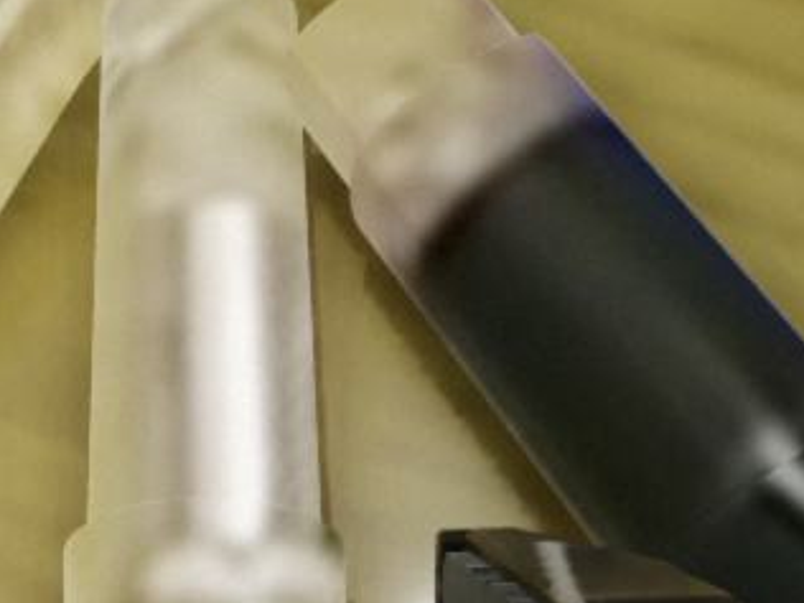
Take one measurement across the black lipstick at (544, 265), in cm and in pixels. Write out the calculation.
Physical span ≈ 2.0 cm
Edge pixels: (449, 348), (657, 168)
Span in pixels = sqrt((657 - 449)^2 + (348 - 168)^2) = 275 px
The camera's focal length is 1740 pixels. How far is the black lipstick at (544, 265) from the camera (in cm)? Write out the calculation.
Depth = focal length * physical span / span in pixels = 1740 * 2.0 / 275 = 12.7 cm
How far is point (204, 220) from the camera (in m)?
0.134
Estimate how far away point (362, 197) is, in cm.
13.6
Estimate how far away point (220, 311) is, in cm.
13.0
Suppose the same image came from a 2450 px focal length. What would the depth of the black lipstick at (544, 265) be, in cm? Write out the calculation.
Depth = focal length * physical span / span in pixels = 2450 * 2.0 / 275 = 17.8 cm
